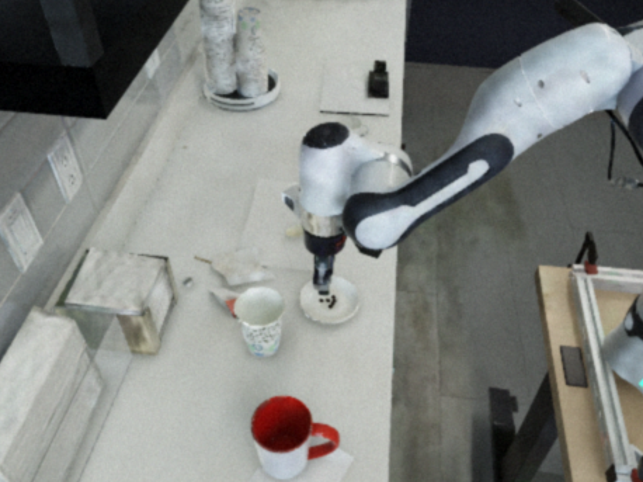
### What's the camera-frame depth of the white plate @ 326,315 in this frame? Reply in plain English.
It's 43.5 in away.

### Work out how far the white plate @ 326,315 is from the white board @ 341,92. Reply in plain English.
I'd say 32.7 in.

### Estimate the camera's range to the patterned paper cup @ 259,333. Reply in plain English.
Around 38.3 in.

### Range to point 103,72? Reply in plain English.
18.7 in or so.

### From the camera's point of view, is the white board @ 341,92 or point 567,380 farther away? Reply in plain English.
My answer is the white board @ 341,92.

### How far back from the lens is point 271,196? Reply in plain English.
Roughly 53.5 in.

